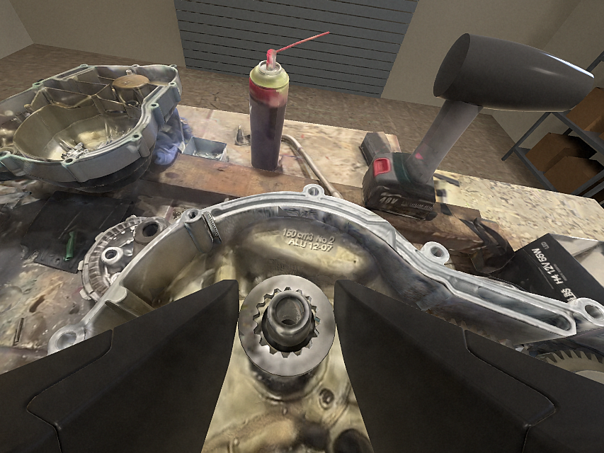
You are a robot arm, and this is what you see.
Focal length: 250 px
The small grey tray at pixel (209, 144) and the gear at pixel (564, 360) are 44.9 centimetres apart.
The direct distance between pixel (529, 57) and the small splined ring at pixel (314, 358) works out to 32.7 centimetres.
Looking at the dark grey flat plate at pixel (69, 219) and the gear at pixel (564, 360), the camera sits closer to the gear.
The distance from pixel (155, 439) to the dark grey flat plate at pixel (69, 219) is 41.1 centimetres.
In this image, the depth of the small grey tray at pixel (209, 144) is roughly 41.1 centimetres.
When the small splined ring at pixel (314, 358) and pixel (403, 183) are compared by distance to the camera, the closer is the small splined ring at pixel (314, 358).
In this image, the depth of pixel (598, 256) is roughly 38.4 centimetres.
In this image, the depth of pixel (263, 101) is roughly 31.4 centimetres.
